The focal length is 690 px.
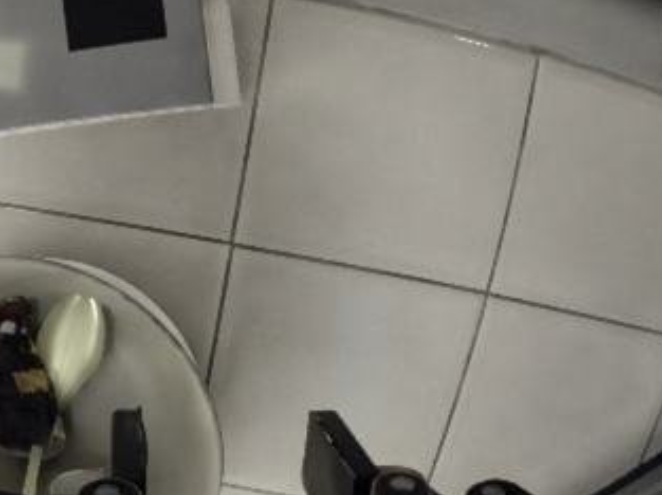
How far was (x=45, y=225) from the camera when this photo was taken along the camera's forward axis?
27.1 centimetres

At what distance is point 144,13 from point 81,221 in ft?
0.612

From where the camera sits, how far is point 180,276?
281mm

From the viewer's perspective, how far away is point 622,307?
30.2 centimetres

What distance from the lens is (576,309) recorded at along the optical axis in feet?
0.985

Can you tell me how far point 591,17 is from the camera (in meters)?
0.274

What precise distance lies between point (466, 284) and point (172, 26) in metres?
0.212

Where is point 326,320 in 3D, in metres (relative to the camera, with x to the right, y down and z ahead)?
(-0.002, 0.030, 0.290)

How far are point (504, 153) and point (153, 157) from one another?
0.474ft

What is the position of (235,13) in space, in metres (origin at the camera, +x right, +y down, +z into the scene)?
(-0.034, -0.092, 0.262)

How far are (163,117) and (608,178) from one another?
7.51 inches

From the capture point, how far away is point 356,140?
0.906 feet

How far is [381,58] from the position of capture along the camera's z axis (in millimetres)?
271

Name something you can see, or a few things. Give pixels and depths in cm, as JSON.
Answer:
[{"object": "spoon", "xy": [70, 331], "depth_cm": 27.4}]

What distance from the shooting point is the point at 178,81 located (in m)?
0.106
